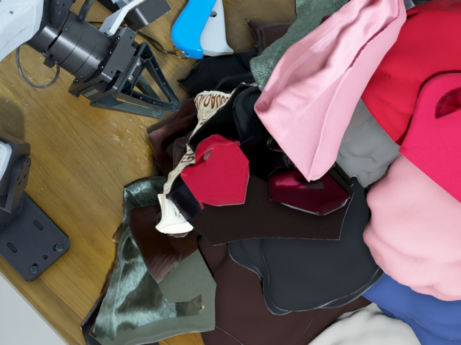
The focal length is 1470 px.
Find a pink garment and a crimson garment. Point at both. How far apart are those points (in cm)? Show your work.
Pink garment: at (331, 71), depth ≈ 153.0 cm
Crimson garment: at (208, 182), depth ≈ 154.6 cm
Difference across the image ≈ 17.3 cm
Depth difference = 154.6 - 153.0 = 1.6 cm
Distance = √(difference across the image² + depth difference²) = √(17.3² + 1.6²) = 17.4 cm
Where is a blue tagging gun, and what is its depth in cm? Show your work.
Pixel: (198, 20)
Opposite edges: (171, 33), (224, 24)
Size in pixels = √((224 - 171)² + (33 - 24)²) = 54 px
True size ≈ 6.7 cm
Depth = focal length × true size / size in pixels = 1470 × 6.7 / 54 = 182.4 cm
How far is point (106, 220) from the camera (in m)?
1.731
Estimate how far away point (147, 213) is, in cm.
165.8
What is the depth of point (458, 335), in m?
1.607
